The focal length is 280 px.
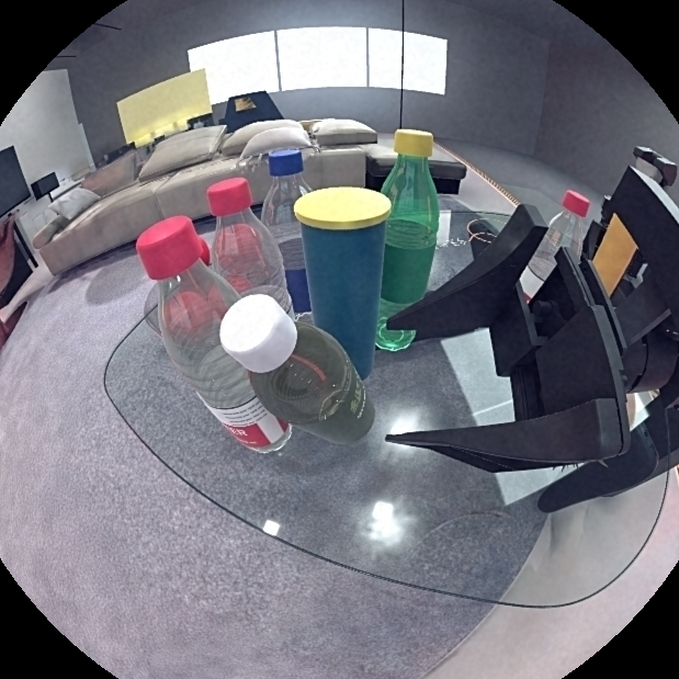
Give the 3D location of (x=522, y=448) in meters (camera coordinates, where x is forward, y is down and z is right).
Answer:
(0.091, 0.045, 0.076)

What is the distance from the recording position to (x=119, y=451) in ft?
1.967

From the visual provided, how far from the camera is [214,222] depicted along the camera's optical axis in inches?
60.34

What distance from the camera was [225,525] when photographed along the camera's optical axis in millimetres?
501

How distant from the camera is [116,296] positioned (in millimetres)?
1099

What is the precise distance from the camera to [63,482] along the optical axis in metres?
0.496

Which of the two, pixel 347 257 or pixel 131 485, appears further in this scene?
pixel 131 485

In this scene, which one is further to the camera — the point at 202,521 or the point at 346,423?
the point at 202,521

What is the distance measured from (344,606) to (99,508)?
70.9 cm

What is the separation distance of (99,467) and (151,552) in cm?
32.7

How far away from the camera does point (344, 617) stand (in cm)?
36.7

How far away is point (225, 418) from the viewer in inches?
7.52

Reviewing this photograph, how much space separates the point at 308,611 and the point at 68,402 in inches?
43.09

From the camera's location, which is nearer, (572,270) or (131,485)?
(572,270)

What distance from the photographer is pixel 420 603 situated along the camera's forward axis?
37.5 cm

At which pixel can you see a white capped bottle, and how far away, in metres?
(344, 412), 0.175 metres

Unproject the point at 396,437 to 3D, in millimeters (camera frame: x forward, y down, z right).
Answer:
(145, 54, 32)

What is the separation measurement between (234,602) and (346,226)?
716 millimetres
